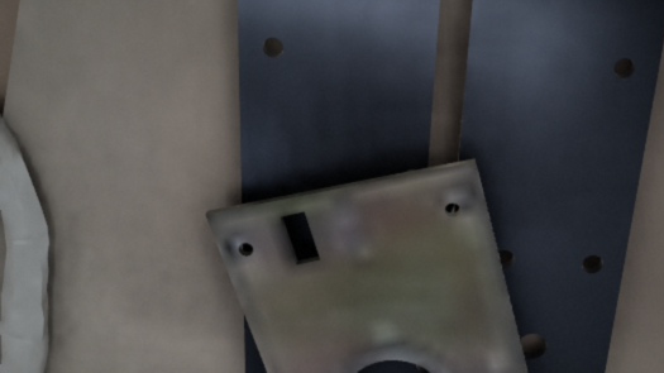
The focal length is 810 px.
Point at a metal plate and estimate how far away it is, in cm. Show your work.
Location: (391, 248)
Edges: (245, 316), (500, 264)
Size in the image = sqrt((500 - 245)**2 + (316 - 264)**2) = 260 px
Real size ~ 4.9 cm
Depth = focal length * real size / size in the image = 810 * 4.9 / 260 = 15.3 cm
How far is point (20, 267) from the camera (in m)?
0.156
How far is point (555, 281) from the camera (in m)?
0.157
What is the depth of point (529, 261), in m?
0.155
